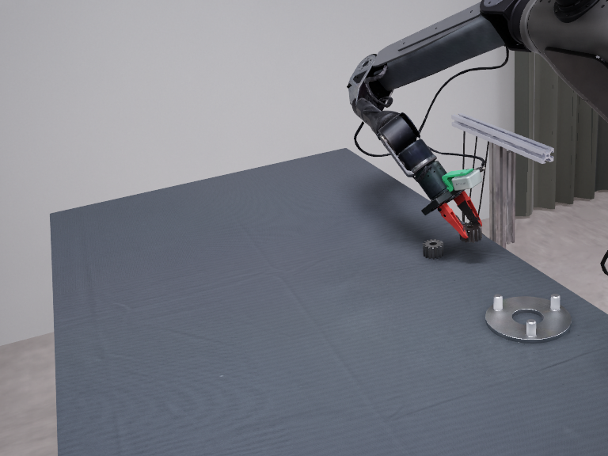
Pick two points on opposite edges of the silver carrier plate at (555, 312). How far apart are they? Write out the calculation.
Actual size: about 13.7 cm
Edges: (485, 318), (571, 318)
Size in pixels = 571 - 485 = 86 px
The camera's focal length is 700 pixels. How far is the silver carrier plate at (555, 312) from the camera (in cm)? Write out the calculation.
Depth = focal length * actual size / size in pixels = 700 * 13.7 / 86 = 111.5 cm
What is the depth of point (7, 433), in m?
2.53
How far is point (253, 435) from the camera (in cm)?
99.5
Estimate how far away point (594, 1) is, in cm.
107.6
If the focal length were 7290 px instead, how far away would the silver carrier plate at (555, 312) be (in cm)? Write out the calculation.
Depth = focal length * actual size / size in pixels = 7290 * 13.7 / 86 = 1161.3 cm
